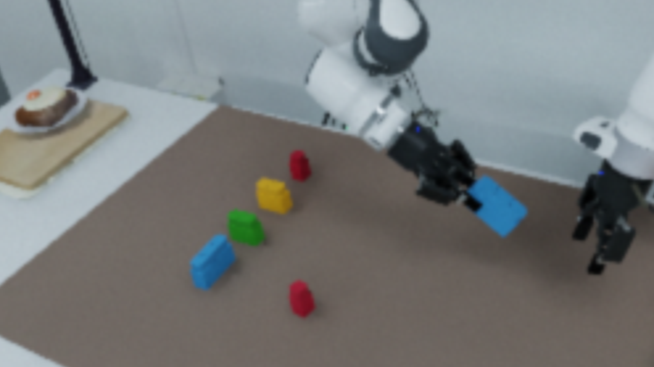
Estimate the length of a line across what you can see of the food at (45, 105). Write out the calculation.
Actual span ≈ 12.6 cm
Edges: (25, 126), (63, 88)
Span in pixels = √((63 − 25)² + (126 − 88)²) = 54 px
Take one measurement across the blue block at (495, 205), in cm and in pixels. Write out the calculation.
Actual span ≈ 9.3 cm
Edges: (475, 185), (516, 226)
Span in pixels = √((516 − 475)² + (226 − 185)²) = 58 px
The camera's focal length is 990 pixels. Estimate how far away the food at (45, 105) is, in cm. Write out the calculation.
Distance from the camera = focal length × actual span / span in pixels = 990 × 12.6 / 54 = 231.0 cm
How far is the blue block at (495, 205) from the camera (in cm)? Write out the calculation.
Distance from the camera = focal length × actual span / span in pixels = 990 × 9.3 / 58 = 158.7 cm
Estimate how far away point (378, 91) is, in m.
1.59
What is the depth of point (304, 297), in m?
1.68
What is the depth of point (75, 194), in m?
2.16
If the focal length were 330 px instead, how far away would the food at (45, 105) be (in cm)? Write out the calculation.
Distance from the camera = focal length × actual span / span in pixels = 330 × 12.6 / 54 = 77.0 cm
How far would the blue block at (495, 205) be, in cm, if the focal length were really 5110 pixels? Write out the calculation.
Distance from the camera = focal length × actual span / span in pixels = 5110 × 9.3 / 58 = 819.4 cm
